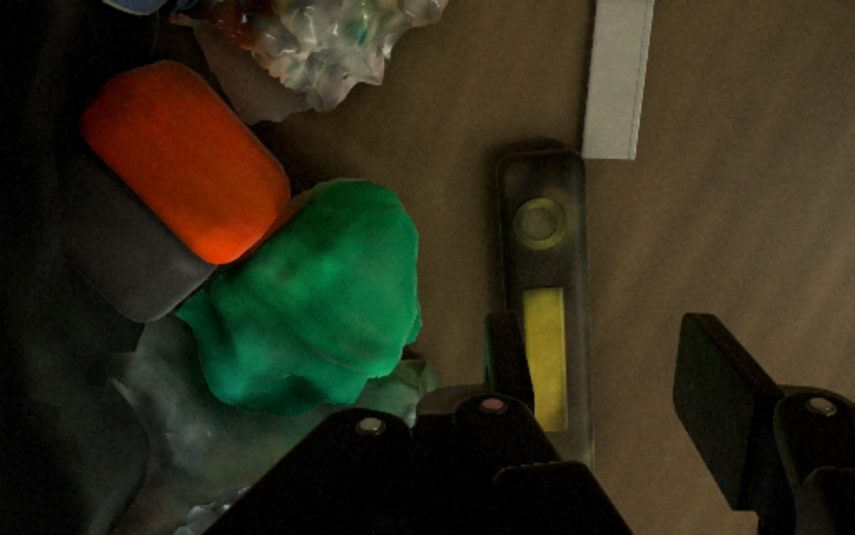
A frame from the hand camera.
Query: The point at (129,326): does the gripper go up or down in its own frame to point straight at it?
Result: In the gripper's own frame, pointing straight at the point at (129,326) requires the gripper to move down.
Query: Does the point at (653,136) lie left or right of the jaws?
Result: Going by the photo, right.
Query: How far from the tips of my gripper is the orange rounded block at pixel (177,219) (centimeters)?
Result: The orange rounded block at pixel (177,219) is 9.9 centimeters away.
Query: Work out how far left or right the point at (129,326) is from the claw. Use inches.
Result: Around 4.6 inches left.
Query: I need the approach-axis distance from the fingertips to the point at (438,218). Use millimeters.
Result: Looks like 82 millimeters.
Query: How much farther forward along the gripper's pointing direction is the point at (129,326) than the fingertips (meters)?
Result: Around 0.054 meters forward.
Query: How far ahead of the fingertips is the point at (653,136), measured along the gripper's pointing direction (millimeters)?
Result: Close to 80 millimeters.
